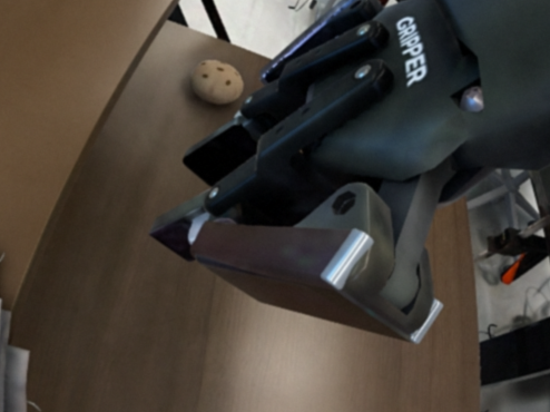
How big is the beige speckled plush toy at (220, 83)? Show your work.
Real size ~ 5.5 cm
Endpoints: (191, 74), (242, 91)
Size in the image = sqrt((242 - 191)**2 + (91 - 74)**2) = 54 px
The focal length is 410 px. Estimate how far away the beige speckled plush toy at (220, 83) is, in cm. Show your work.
Depth = focal length * real size / size in the image = 410 * 5.5 / 54 = 41.8 cm
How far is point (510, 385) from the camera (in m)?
1.195
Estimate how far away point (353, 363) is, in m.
0.324
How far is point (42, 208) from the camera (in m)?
0.169
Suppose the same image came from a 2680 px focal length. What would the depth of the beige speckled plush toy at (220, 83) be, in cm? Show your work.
Depth = focal length * real size / size in the image = 2680 * 5.5 / 54 = 273.0 cm
